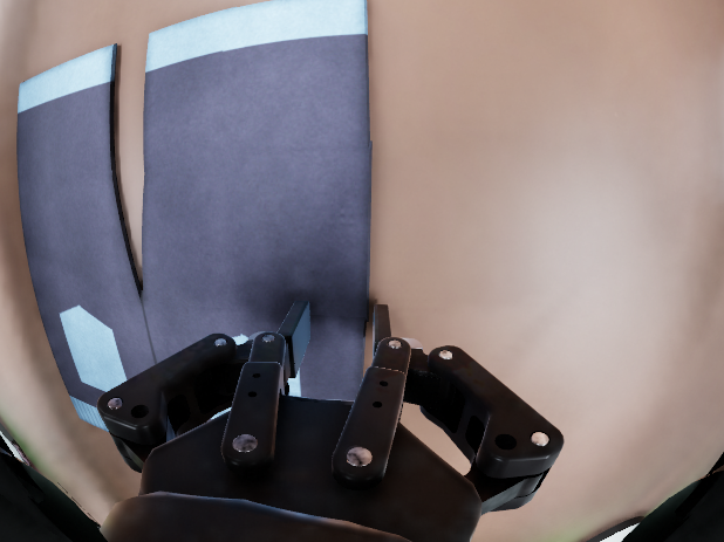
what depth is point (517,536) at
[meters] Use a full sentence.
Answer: Seen from the camera, point (517,536) lies at a depth of 0.256 meters.
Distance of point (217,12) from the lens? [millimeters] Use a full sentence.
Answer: The range from the camera to point (217,12) is 119 millimeters.
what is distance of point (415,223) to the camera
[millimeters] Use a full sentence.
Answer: Measured from the camera, point (415,223) is 155 millimeters away.
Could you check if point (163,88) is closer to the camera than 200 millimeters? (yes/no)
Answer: yes
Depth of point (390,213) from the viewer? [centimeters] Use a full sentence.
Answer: The distance between the lens and point (390,213) is 15.4 centimeters.
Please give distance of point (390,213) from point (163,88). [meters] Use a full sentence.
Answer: In the real scene, point (390,213) and point (163,88) are separated by 0.135 meters, point to point.
